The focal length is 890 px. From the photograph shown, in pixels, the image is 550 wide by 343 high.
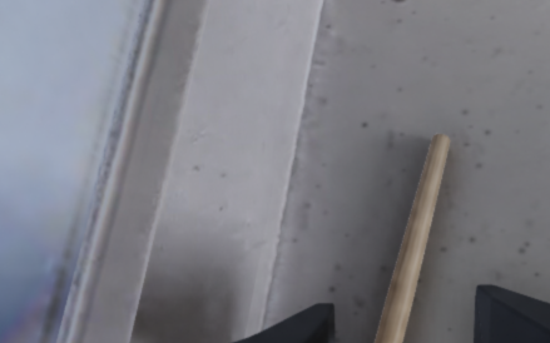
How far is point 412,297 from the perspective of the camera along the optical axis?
15.5 cm

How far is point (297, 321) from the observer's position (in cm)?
11.0

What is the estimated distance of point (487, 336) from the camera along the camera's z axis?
0.113m

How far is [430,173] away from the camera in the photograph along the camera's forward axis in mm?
159

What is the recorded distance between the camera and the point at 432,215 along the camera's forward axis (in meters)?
0.159

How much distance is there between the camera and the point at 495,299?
107mm

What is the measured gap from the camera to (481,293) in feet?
0.391

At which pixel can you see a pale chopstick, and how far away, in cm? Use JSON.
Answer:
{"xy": [397, 294], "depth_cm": 15.4}

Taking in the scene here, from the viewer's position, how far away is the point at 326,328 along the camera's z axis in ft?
0.365
